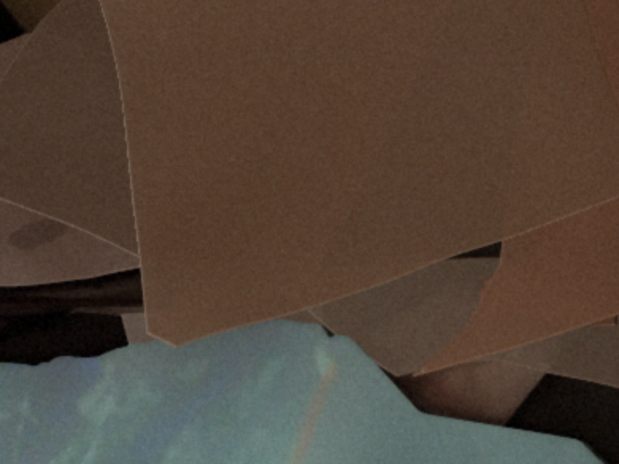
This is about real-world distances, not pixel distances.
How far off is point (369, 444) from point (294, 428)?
0.04m

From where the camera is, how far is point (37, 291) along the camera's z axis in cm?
60.5

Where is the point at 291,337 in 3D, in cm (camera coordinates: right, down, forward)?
(-1.0, 5.8, 58.0)

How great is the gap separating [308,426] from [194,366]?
73 mm

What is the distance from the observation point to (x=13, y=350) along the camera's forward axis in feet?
2.10

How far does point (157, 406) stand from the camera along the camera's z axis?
1.918ft

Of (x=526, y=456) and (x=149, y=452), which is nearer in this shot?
(x=526, y=456)

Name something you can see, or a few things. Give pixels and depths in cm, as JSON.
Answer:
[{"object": "flat tan sheet", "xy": [0, 232], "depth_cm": 62.4}, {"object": "large tan sheet", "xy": [443, 119], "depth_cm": 58.0}]

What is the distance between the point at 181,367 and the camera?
1.926 feet

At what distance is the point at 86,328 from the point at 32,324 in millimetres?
32

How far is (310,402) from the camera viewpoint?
1.863ft

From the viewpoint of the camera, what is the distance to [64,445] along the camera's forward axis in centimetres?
59.7

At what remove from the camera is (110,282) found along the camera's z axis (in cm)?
59.2

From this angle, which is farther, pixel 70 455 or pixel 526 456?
pixel 70 455

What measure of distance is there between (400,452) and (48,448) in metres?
0.20

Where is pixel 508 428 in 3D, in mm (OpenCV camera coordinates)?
(104, 103, 535)

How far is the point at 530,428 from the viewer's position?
0.54 meters
